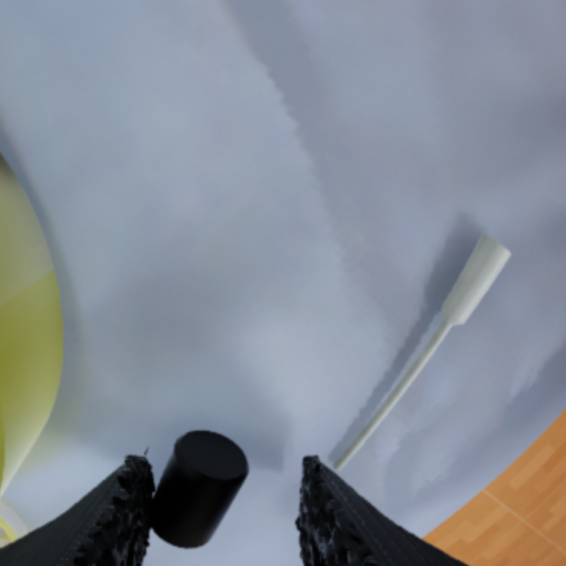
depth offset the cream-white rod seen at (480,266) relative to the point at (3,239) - 2.2 cm
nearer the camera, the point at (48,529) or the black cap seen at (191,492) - the point at (48,529)
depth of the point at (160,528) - 8.5 cm
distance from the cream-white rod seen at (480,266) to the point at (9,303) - 9.1 cm
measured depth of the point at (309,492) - 8.3 cm
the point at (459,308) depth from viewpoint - 8.6 cm
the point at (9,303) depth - 6.1 cm
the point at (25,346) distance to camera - 6.5 cm
